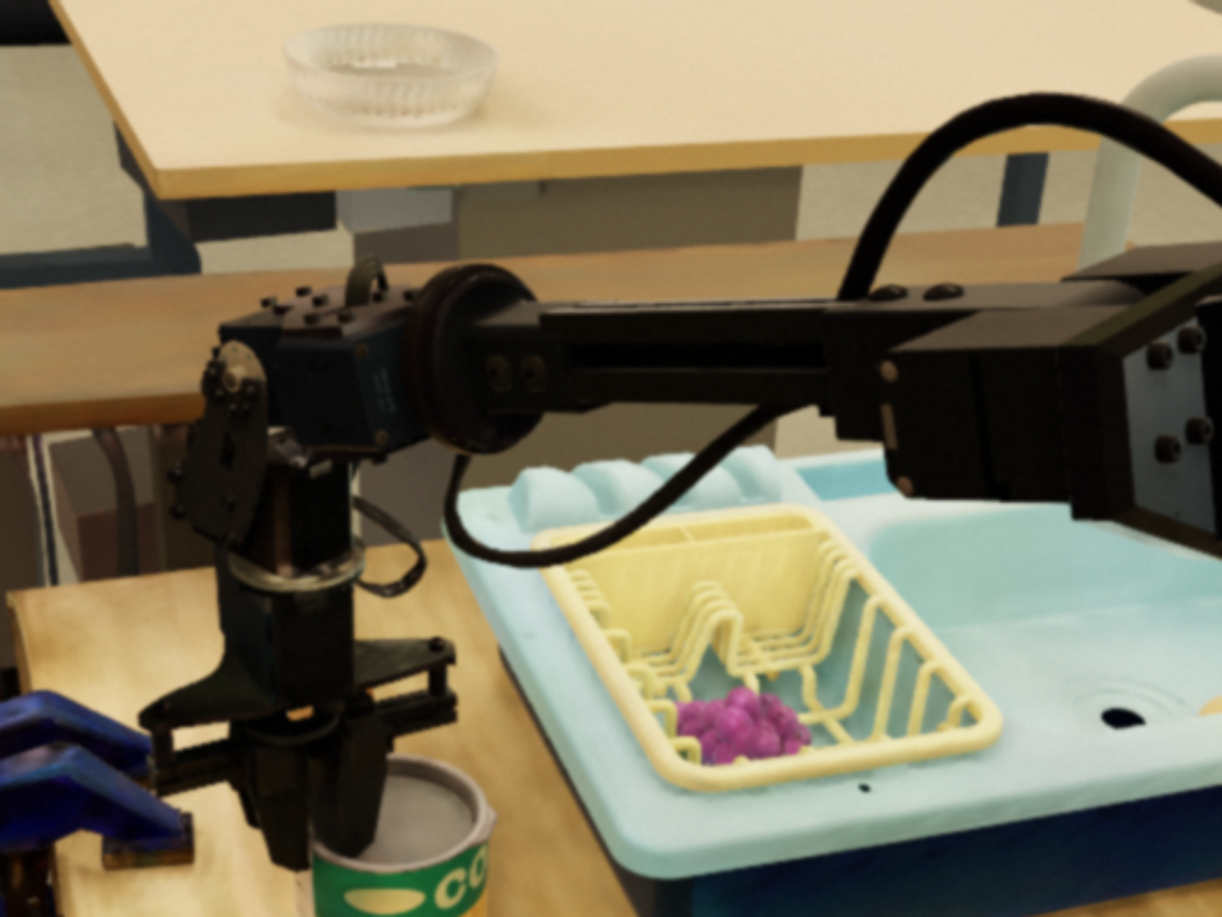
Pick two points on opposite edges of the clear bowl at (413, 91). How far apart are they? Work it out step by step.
Real span ≈ 16.5 cm
Edge pixels: (289, 75), (495, 75)
Span in the image = 495 − 289 = 206 px
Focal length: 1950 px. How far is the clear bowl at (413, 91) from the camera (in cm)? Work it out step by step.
Distance = focal length × real span ÷ span in the image = 1950 × 16.5 ÷ 206 = 156.2 cm
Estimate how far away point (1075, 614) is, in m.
0.882
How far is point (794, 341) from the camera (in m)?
0.422
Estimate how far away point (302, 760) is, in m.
0.606
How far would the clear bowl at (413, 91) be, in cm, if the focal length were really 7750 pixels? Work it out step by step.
Distance = focal length × real span ÷ span in the image = 7750 × 16.5 ÷ 206 = 620.8 cm
